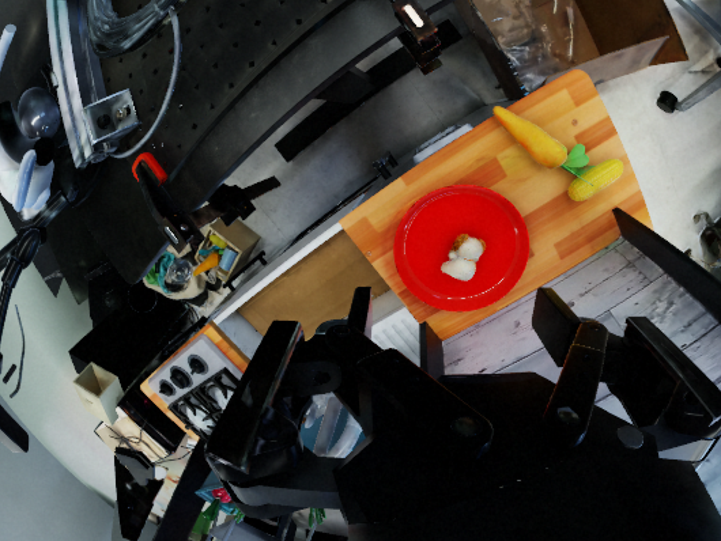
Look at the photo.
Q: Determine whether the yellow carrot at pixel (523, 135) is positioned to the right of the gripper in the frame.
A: Yes.
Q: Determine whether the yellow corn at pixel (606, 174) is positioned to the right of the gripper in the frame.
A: Yes.
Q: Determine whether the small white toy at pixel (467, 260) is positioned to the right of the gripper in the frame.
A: Yes.
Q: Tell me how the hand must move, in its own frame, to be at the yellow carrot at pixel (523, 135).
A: Using the gripper's own axes, the move from the fingertips to the yellow carrot at pixel (523, 135) is 12.0 centimetres to the right, 8.7 centimetres up and 25.5 centimetres forward.
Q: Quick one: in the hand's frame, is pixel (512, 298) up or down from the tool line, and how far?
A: The gripper's vertical error to pixel (512, 298), expressed in its own frame, is 14.7 centimetres down.
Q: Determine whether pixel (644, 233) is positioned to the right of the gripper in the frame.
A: Yes.
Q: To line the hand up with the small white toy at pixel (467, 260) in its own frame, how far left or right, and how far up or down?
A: Move 5.9 centimetres to the right and 7.4 centimetres down.
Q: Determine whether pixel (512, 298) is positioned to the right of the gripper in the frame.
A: Yes.
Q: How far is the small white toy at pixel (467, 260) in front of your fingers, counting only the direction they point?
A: Close to 26.1 centimetres.
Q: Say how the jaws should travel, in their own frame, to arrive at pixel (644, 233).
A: The TCP reaches pixel (644, 233) after a tool-frame translation of 27.4 centimetres to the right, 1.3 centimetres down and 19.4 centimetres forward.
